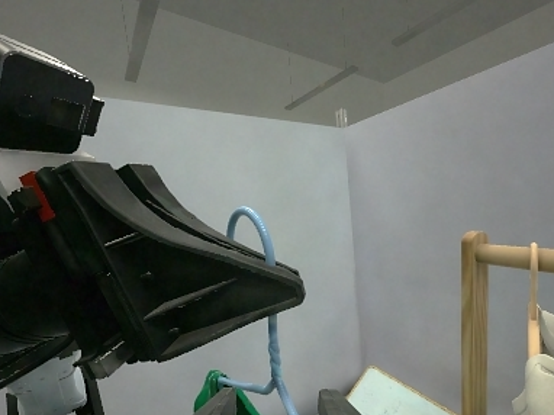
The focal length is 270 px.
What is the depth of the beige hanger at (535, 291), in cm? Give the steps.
True size ≈ 14.0 cm
Opposite edges: (535, 242), (535, 355)
Size in the image = 355 - 242 = 113 px
Depth = focal length · true size / size in the image = 270 · 14.0 / 113 = 33.5 cm
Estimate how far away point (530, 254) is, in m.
0.351
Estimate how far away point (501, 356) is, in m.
0.637
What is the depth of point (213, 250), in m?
0.131
